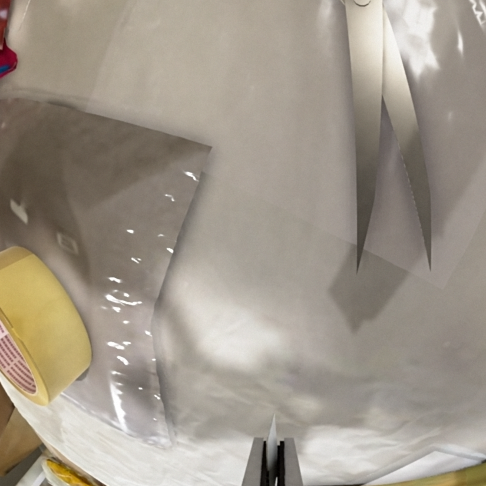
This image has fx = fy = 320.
* **depth to the white sheet @ (443, 464):** 17 cm
* **hand lateral shift for the white sheet @ (443, 464):** 12 cm right
* **the white sheet @ (443, 464) height off gripper centerline, wrist view:** 6 cm down
